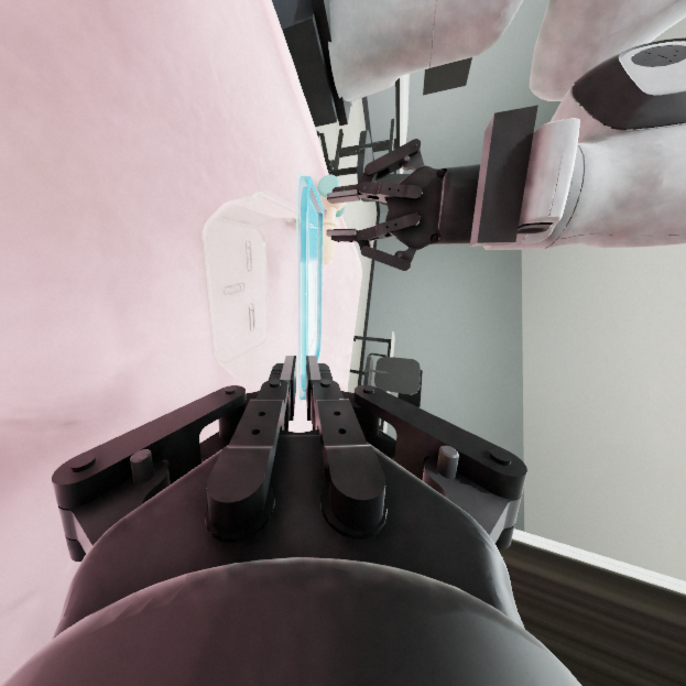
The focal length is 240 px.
the spot at pixel (308, 26) vs the spot at pixel (487, 468), which is further away
Reply in plain English. Answer: Farther: the spot at pixel (308, 26)
From where this photo was taken, how far away is the spot at pixel (594, 111)? Reply in plain English. Answer: Maybe 21.9 centimetres.
Let me know the depth of the spot at pixel (281, 435). Reply in plain English. Answer: The depth is 8.1 centimetres.
Based on this photo, what's the distance between the spot at pixel (487, 468) and the spot at pixel (345, 405)? Reply in plain English. Answer: Close to 4.2 centimetres.
